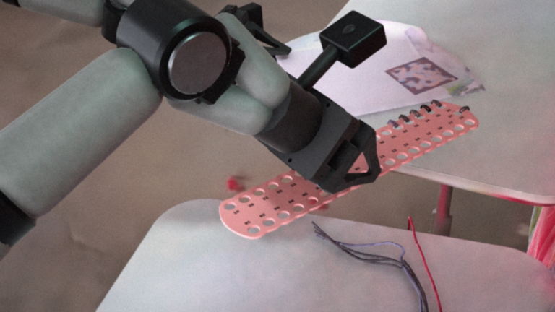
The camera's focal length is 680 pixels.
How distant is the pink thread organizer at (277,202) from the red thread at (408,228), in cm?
15

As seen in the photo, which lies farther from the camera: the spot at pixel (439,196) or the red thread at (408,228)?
spot at pixel (439,196)

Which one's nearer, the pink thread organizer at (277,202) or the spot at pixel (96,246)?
pink thread organizer at (277,202)

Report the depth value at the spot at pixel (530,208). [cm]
205

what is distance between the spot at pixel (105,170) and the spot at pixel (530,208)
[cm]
137

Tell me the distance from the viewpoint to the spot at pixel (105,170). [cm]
230

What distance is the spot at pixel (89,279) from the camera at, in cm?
189

